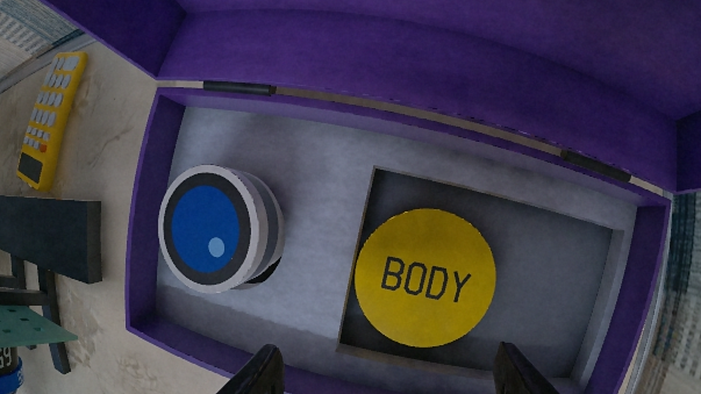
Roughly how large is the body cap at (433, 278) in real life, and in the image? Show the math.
Actual size ≈ 6.4 cm
Edges: (354, 278), (496, 278)
Size in pixels = 496 - 354 = 142 px
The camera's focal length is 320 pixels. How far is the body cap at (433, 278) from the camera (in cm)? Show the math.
Distance from the camera = focal length · actual size / size in pixels = 320 · 6.4 / 142 = 14.4 cm
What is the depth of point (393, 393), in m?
0.15
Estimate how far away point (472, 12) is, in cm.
9.9
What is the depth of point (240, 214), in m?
0.12
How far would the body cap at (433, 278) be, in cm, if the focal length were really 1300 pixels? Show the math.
Distance from the camera = focal length · actual size / size in pixels = 1300 · 6.4 / 142 = 58.6 cm
